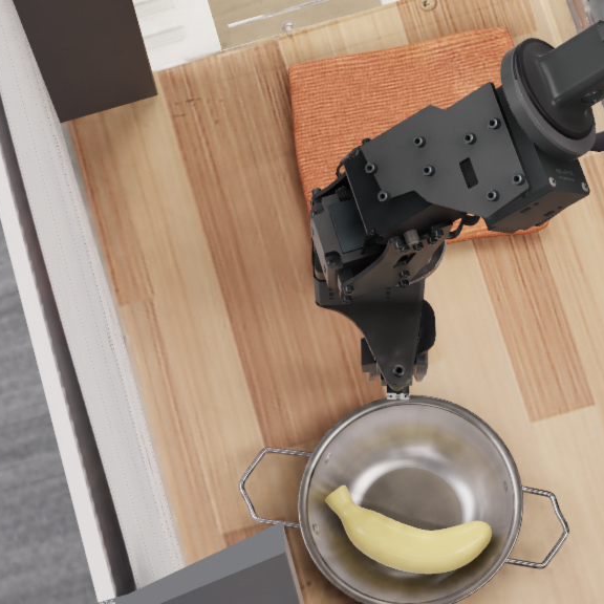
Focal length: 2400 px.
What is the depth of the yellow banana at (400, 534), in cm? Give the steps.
Physical span ≈ 6.3 cm
Endpoints: (340, 519), (478, 555)
Apparent span = √((478 − 340)² + (555 − 519)²) = 143 px
Depth = focal length × physical span / apparent span = 2400 × 6.3 / 143 = 105.7 cm
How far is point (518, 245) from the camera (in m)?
1.134
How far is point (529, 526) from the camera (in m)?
1.093
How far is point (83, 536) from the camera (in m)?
0.699
